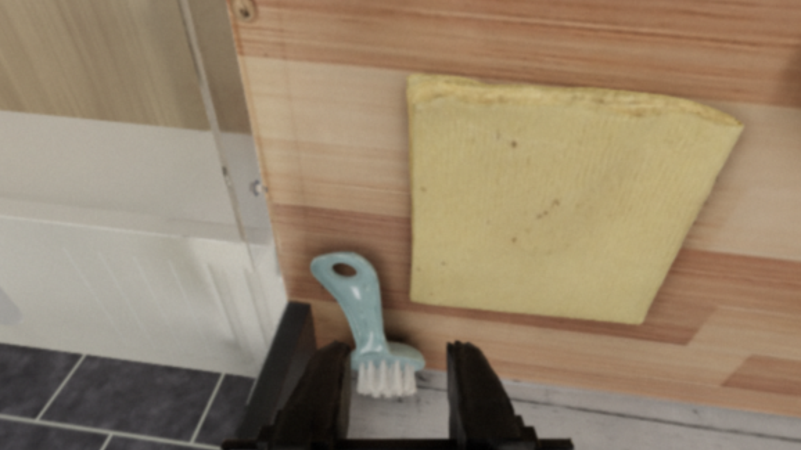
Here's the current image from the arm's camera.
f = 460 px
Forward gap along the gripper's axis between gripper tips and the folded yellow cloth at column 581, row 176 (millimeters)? 26 mm
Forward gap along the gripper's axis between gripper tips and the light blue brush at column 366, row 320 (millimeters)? 62 mm
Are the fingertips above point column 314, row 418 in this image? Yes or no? Yes
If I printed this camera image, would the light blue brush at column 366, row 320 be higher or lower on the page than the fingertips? Higher
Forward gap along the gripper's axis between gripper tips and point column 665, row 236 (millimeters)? 27 mm
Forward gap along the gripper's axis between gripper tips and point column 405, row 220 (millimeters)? 50 mm
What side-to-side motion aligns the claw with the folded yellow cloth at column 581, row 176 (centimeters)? Right 6.5 cm
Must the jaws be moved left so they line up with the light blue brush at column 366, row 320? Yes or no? Yes
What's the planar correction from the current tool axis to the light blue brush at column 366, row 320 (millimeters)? Left 16 mm; down 21 mm
